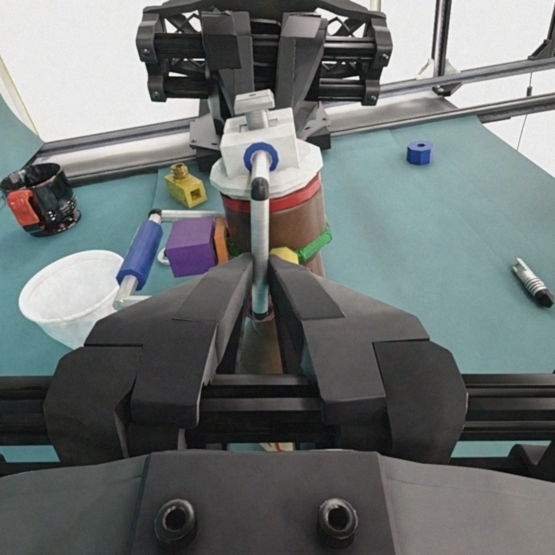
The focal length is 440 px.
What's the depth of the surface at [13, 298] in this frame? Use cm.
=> Estimated at 44.7 cm.
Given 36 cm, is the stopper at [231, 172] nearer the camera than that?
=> yep
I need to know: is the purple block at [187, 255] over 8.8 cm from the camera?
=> yep
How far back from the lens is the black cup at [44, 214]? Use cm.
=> 51.7 cm or so.
